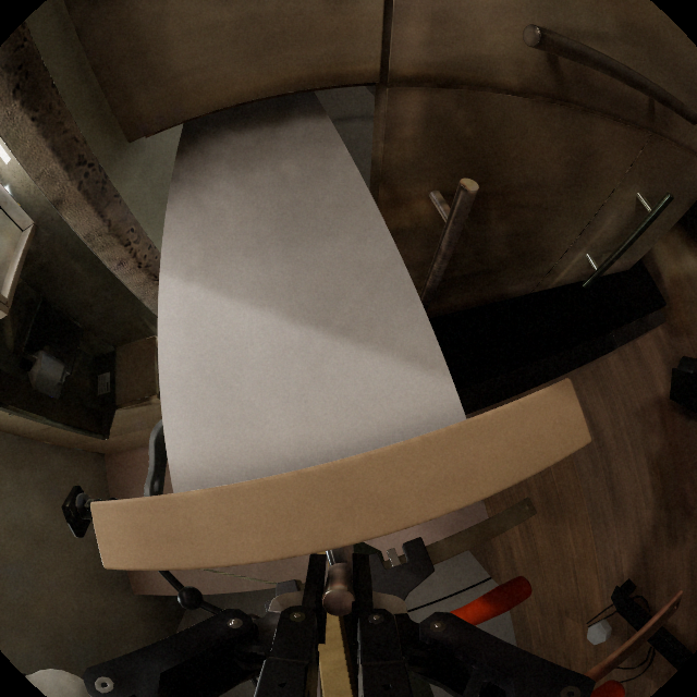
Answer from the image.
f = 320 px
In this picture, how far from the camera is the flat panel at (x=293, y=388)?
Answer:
roughly 8.8 centimetres
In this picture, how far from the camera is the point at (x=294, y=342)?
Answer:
roughly 9.3 centimetres
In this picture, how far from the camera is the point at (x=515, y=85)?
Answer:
roughly 12.2 centimetres
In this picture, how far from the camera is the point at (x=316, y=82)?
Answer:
roughly 11.1 centimetres
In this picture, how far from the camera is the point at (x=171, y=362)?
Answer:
roughly 9.0 centimetres
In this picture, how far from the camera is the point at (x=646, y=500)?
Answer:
roughly 54.0 centimetres
